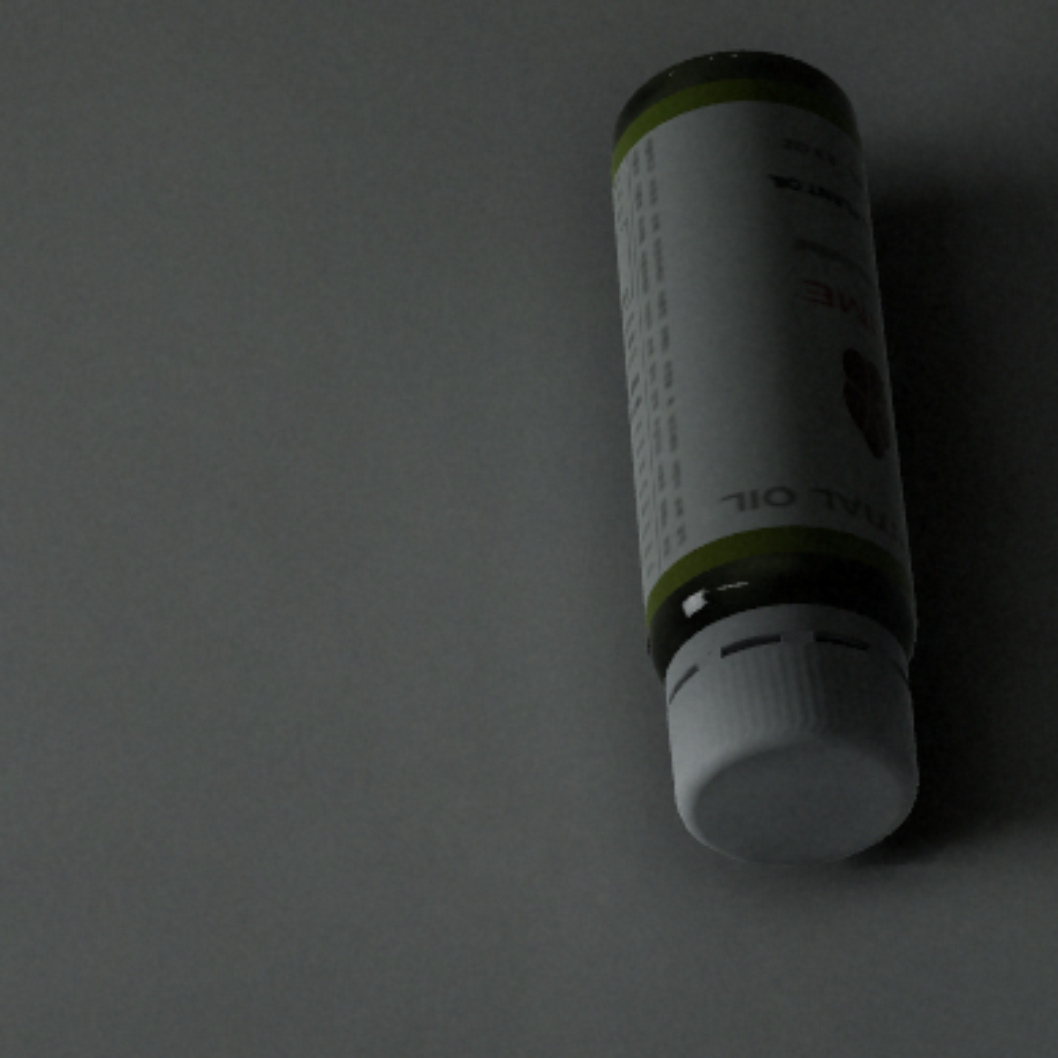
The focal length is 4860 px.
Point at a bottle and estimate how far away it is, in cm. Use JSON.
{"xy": [749, 178], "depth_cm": 44.1}
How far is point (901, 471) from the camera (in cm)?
45.1
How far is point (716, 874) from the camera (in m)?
0.430
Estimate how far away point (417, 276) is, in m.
0.474
